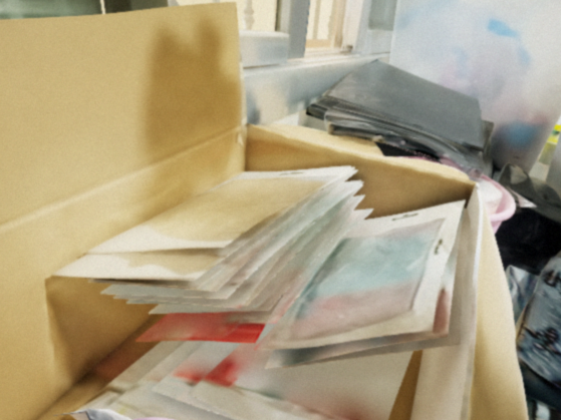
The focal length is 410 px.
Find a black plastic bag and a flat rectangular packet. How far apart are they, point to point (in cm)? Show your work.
Black plastic bag: at (447, 121), depth ~ 60.9 cm
Flat rectangular packet: at (304, 326), depth ~ 27.6 cm
Offset across the image ~ 30.7 cm
Depth offset = 60.9 - 27.6 = 33.3 cm
Straight-line distance = sqrt(offset across the image**2 + depth offset**2) = sqrt(30.7**2 + 33.3**2) = 45.3 cm
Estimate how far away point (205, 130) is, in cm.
39.7
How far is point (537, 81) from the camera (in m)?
0.758
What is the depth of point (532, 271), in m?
0.555
